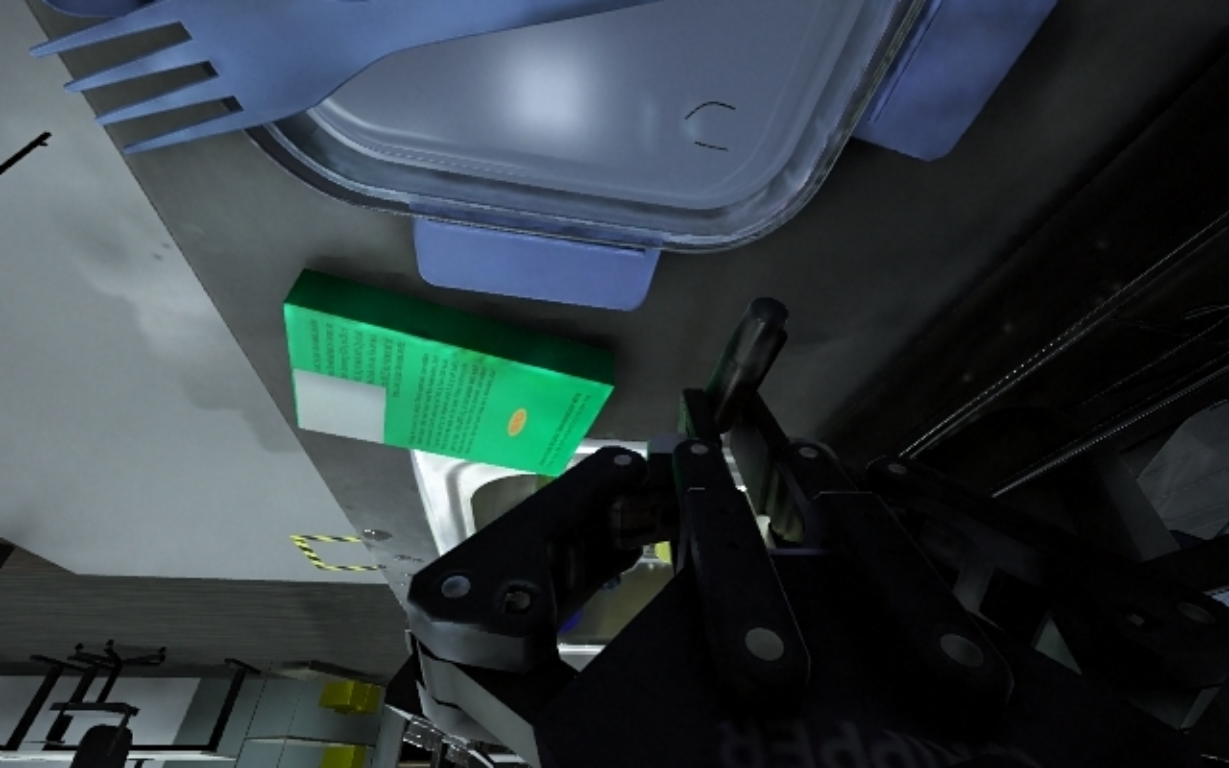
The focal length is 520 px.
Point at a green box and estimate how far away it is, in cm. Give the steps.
Pixel: (356, 329)
Edge pixels: (288, 343), (591, 425)
Size in pixels = √((591 − 288)² + (425 − 343)²) = 314 px
Actual size ≈ 12.7 cm
Distance from the camera = focal length × actual size ÷ size in pixels = 520 × 12.7 ÷ 314 = 21.0 cm
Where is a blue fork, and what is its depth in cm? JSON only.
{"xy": [273, 64], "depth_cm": 12.4}
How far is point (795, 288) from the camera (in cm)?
20.7
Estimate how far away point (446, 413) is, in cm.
23.2
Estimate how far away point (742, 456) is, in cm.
15.4
